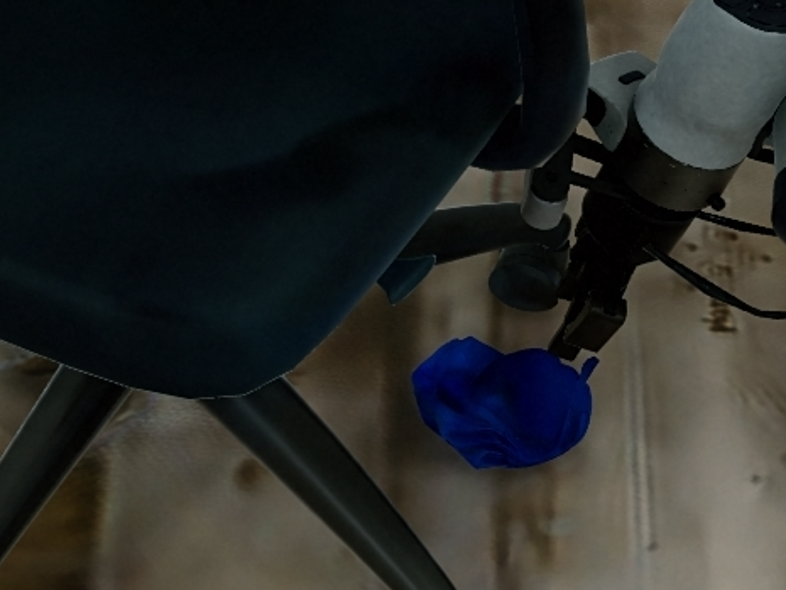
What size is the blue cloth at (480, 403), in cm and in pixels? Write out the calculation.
Real size ≈ 13.5 cm
Edges: (414, 393), (589, 422)
Apparent size = sqrt((589 - 414)^2 + (422 - 393)^2) = 177 px
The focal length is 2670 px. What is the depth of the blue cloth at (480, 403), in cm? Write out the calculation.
Depth = focal length * real size / apparent size = 2670 * 13.5 / 177 = 203.6 cm
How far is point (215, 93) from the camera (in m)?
1.629
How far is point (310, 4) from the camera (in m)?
1.687
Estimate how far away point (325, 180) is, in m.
1.586
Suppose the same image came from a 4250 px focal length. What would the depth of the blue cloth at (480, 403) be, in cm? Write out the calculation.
Depth = focal length * real size / apparent size = 4250 * 13.5 / 177 = 324.2 cm
